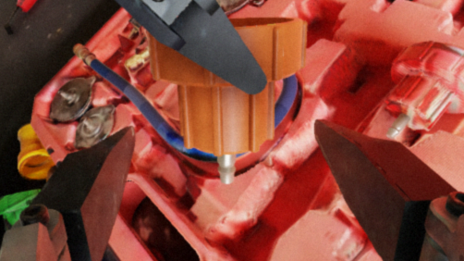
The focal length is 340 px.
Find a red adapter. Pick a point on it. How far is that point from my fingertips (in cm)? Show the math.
Where the fingertips would meet: pixel (223, 125), depth ≈ 13.5 cm
Red adapter: pixel (417, 105), depth ≈ 25.9 cm
Ahead = object depth − fingertip depth = 25.9 − 13.5 = 12.4 cm
Right of the fingertips ≈ 16.0 cm
Down from the fingertips ≈ -0.9 cm
Distance = √(ahead² + right² + down²) = √(12.4² + 16.0² + (-0.9)²) = 20.3 cm
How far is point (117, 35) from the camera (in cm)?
49.6
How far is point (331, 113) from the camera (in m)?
0.340
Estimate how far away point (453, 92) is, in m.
0.262
